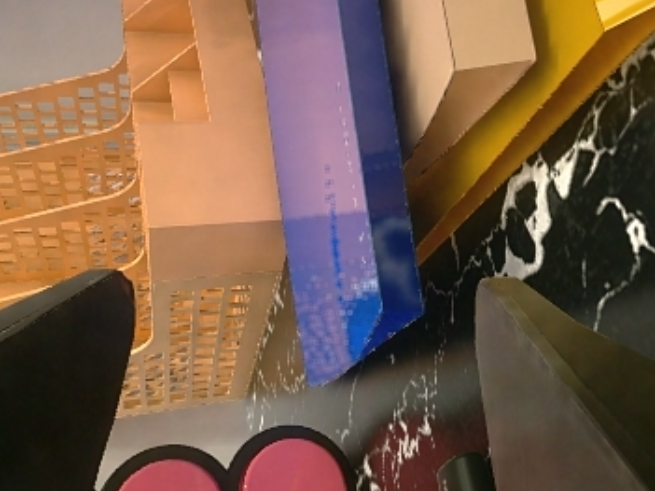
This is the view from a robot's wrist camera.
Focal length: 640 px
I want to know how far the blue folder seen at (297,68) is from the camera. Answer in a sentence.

From the lens, the blue folder seen at (297,68) is about 31.0 centimeters away.

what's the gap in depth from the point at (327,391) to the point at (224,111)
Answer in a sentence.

Along the optical axis, the point at (224,111) is offset behind the point at (327,391) by 7.6 centimeters.

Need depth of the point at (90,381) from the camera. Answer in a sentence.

From the look of it, the point at (90,381) is 9.3 centimeters from the camera.

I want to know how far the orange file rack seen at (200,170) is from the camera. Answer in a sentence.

In this image, the depth of the orange file rack seen at (200,170) is roughly 41.3 centimeters.

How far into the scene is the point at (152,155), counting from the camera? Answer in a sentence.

The z-distance from the camera to the point at (152,155) is 41.2 centimeters.

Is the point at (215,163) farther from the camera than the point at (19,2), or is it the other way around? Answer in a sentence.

Of the point at (215,163) and the point at (19,2), the one farther from the camera is the point at (19,2).

